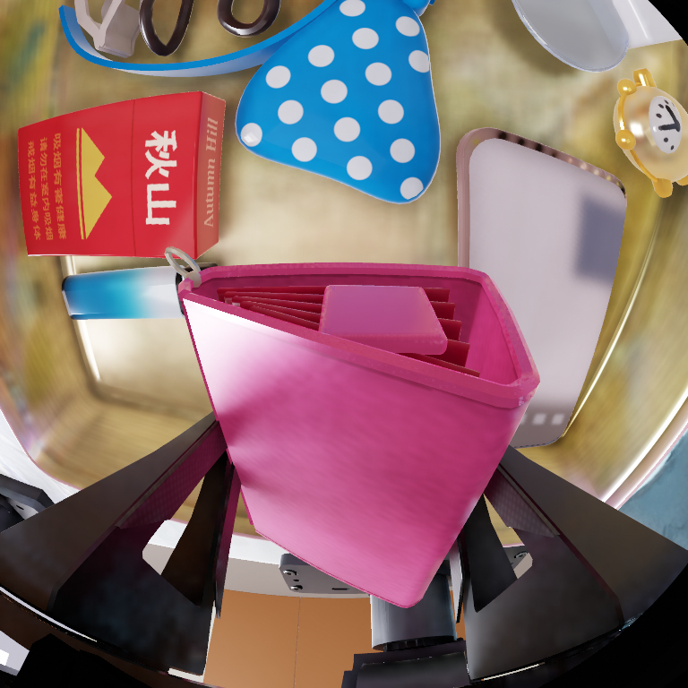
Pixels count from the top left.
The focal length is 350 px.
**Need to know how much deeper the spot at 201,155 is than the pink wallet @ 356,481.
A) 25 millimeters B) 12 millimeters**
A) 25 millimeters

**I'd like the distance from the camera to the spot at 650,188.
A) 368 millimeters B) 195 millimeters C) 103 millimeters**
C) 103 millimeters

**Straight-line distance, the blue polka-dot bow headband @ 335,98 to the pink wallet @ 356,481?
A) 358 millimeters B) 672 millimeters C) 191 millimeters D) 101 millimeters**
D) 101 millimeters

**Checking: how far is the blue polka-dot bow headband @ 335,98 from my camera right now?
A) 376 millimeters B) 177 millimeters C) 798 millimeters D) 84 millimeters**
D) 84 millimeters

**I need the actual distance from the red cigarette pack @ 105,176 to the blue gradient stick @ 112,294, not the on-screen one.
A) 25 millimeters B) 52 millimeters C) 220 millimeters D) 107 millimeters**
B) 52 millimeters

